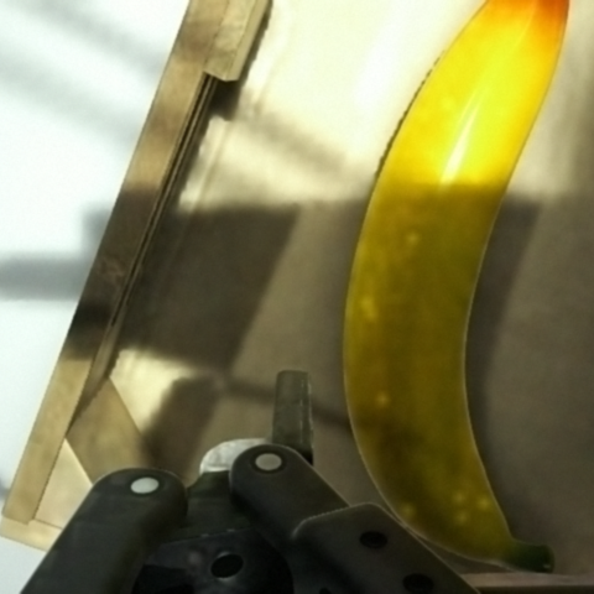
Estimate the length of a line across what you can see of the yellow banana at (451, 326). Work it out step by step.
Physical span: about 15.0 cm
Edge pixels: (446, 549), (459, 31)
Apparent span = sqrt((459 - 446)^2 + (549 - 31)^2) = 518 px
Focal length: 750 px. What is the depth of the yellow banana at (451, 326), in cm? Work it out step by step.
Distance = focal length * physical span / apparent span = 750 * 15.0 / 518 = 21.7 cm
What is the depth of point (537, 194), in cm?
23.2
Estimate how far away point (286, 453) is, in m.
0.12
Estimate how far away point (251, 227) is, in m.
0.23
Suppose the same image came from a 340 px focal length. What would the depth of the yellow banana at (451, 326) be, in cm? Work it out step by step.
Distance = focal length * physical span / apparent span = 340 * 15.0 / 518 = 9.8 cm
